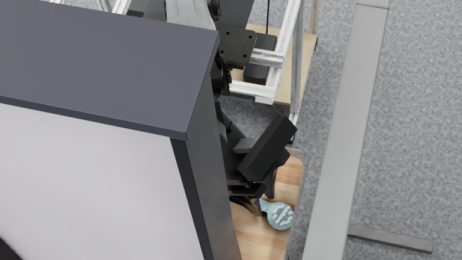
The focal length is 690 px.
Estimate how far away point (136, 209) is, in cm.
69.6
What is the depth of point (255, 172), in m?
0.852
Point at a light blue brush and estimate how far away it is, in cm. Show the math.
Location: (283, 211)
Edges: (273, 227), (277, 202)
Span in pixels = √((277 - 273)² + (227 - 202)²) = 25 px
Physical span ≈ 3.8 cm
Distance = focal length × physical span / span in pixels = 690 × 3.8 / 25 = 104.9 cm
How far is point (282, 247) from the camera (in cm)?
100.7
